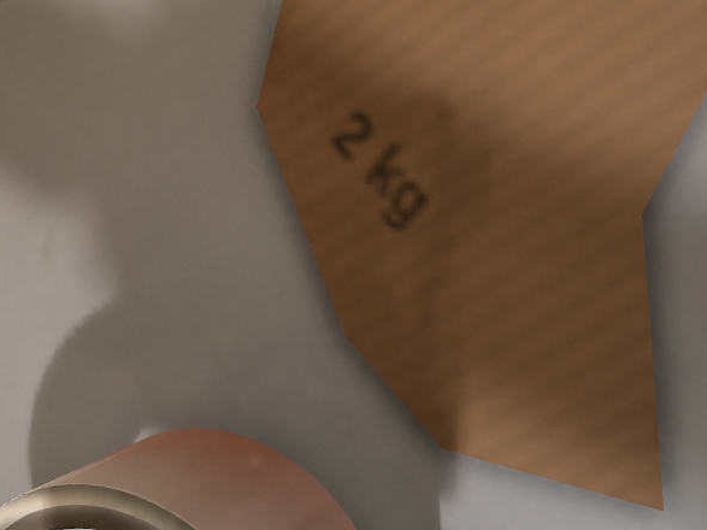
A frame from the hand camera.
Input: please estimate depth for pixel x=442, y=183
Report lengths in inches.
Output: Maybe 8.4 in.
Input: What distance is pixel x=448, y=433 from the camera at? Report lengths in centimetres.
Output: 20.9 cm.
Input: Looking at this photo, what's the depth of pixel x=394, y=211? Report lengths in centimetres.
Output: The depth is 21.6 cm.
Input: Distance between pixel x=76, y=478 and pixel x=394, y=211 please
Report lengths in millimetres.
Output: 111 mm or so.
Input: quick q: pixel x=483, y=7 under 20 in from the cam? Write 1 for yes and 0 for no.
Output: 1
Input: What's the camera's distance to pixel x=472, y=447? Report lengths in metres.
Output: Around 0.207 m.
